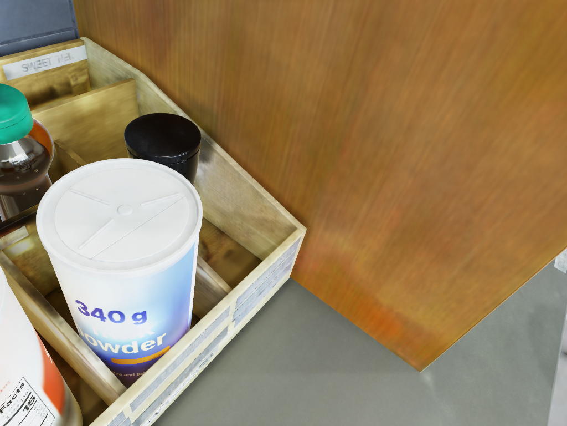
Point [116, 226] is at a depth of 190mm.
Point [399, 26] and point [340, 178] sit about 119mm from each other.
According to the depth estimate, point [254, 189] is 361mm from the camera.
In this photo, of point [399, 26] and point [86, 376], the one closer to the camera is point [399, 26].
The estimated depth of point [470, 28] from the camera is 202mm.
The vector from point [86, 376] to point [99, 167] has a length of 167mm.
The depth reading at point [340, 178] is 307mm.
